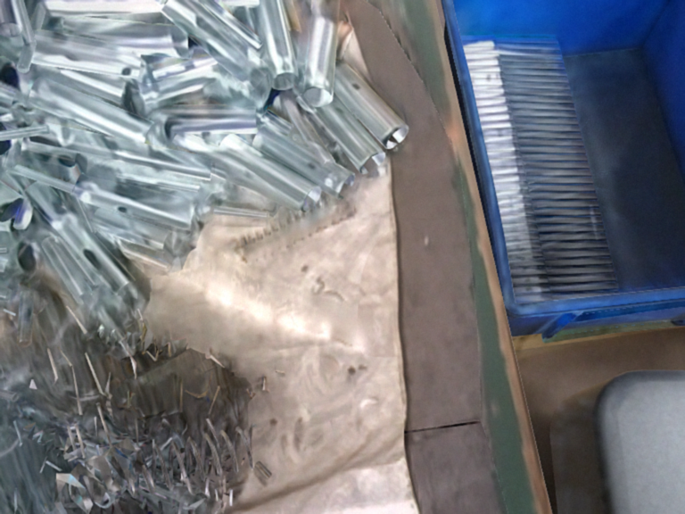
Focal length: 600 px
Question: From where this photo was taken, how far away is the grey tube at [369, 117]? In centimeters, please. Reply in plain English.
Answer: The photo places the grey tube at [369, 117] at a depth of 40.8 cm.

Question: Depth-wise, the surface at [313, 391] or the surface at [590, 178]: which comes first? Reply in plain English.
Answer: Comparing the surface at [313, 391] and the surface at [590, 178], the smaller distance from the camera belongs to the surface at [313, 391].

Question: What's the distance to the surface at [277, 147] from the camera position? In centimeters, please. Reply in plain English.
Answer: The surface at [277, 147] has a depth from the camera of 40.3 cm.

Question: What's the distance from my viewpoint to the surface at [320, 280]? In centimeters, please. Reply in plain English.
Answer: The distance from the camera to the surface at [320, 280] is 38.9 cm.

